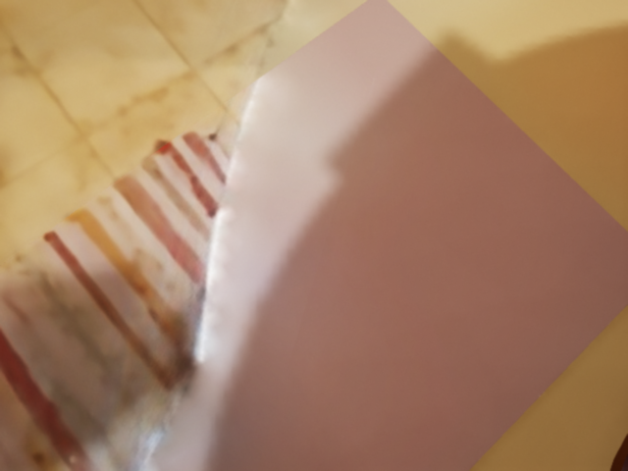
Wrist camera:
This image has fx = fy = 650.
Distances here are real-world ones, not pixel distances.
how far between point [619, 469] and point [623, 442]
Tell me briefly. About 1.9 inches apart.
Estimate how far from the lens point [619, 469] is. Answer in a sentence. It's about 33.1 inches away.
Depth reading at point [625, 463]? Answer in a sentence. Point [625, 463] sits about 33.0 inches away.
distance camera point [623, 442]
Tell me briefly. Depth: 34.5 inches.
